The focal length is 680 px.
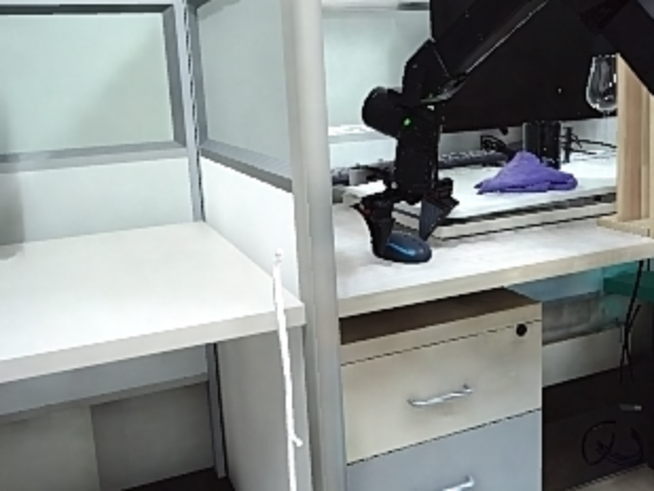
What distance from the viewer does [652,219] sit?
1.021 m

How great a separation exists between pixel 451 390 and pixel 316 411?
31.9 centimetres

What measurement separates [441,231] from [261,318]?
15.05 inches

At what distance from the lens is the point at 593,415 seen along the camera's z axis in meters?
1.670

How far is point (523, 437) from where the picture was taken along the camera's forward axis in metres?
1.151

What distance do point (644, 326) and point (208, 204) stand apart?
133.9 cm

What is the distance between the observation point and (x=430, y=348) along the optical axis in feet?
3.423

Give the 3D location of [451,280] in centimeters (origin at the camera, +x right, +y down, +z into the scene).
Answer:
(16.4, 4.4, 88.9)

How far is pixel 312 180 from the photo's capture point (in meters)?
0.758

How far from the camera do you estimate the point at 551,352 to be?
1.786 m

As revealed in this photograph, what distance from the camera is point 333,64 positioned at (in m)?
1.416

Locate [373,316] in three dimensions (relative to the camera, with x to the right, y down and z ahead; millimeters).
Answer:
(76, 111, 1092)

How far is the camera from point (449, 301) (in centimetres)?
114.0
